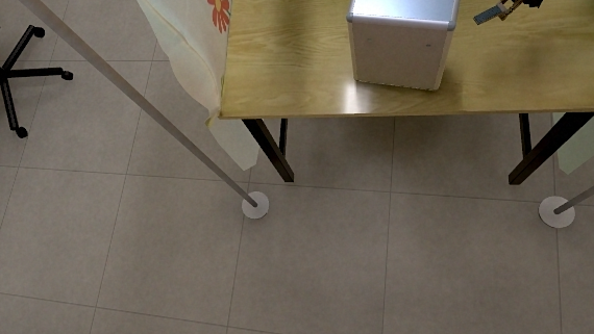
Q1. Can you measure the rectangular box at (x=417, y=32) to point (x=550, y=223)? Round it.
A1. 1.1 meters.

Q2. Quick one: depth of the rectangular box at (x=417, y=32)? Round it.
A2. 0.9 meters.

Q3. What depth does the camera see point (x=451, y=31) at? Round it.
A3. 0.9 meters.

Q4. Estimate how far point (x=553, y=296) lies from point (x=451, y=31) in the physical scene. Round it.
A4. 1.2 meters.

